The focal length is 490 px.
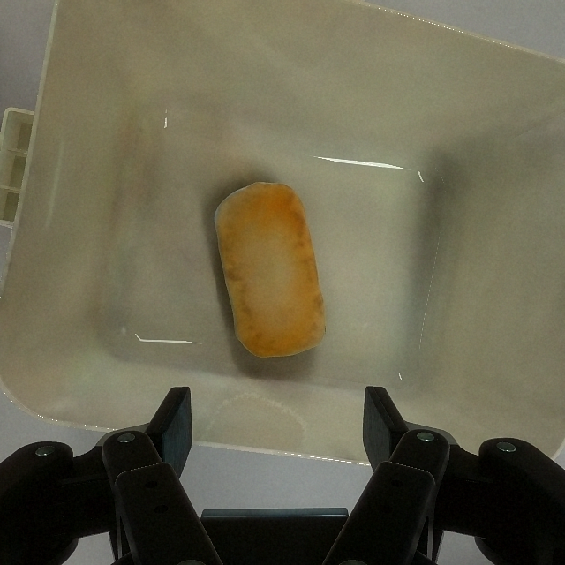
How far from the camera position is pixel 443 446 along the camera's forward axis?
0.401 feet

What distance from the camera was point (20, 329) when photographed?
20.5 centimetres

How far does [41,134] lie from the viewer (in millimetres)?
192

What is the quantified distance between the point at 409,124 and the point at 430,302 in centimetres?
12.0

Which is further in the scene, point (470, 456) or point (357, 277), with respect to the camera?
point (357, 277)

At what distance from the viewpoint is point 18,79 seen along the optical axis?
12.38 inches

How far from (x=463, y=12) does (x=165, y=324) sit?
1.015ft

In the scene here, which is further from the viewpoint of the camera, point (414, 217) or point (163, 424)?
point (414, 217)

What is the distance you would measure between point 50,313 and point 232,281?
0.10 metres

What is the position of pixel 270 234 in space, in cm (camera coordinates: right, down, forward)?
(-0.7, -2.9, 29.4)

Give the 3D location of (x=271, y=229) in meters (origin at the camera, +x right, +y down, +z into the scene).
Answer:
(-0.007, -0.032, 0.294)

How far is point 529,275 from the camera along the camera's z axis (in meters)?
0.26

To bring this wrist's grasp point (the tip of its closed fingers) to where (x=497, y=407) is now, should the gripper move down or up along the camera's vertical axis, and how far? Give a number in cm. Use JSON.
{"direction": "down", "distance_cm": 2.1}

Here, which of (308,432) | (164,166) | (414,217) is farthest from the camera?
(414,217)

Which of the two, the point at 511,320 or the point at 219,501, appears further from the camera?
the point at 219,501

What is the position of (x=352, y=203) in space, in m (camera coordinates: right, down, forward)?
(0.049, -0.055, 0.343)

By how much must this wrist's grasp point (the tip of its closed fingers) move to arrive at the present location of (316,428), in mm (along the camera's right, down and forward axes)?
(18, 24, 58)

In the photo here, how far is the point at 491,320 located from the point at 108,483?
0.23 m

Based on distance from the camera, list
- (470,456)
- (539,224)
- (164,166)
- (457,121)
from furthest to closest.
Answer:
(164,166) → (457,121) → (539,224) → (470,456)

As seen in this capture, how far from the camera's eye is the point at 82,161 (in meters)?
0.24

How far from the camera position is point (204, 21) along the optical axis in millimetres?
233

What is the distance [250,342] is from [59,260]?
11.3 centimetres

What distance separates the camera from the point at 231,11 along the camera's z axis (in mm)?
222

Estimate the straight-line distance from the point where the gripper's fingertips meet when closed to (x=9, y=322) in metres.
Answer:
0.11

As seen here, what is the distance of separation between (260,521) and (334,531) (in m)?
0.01

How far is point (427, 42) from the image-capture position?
224 mm

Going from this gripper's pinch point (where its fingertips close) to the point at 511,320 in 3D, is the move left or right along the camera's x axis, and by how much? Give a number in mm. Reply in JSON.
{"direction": "right", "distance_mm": 125}
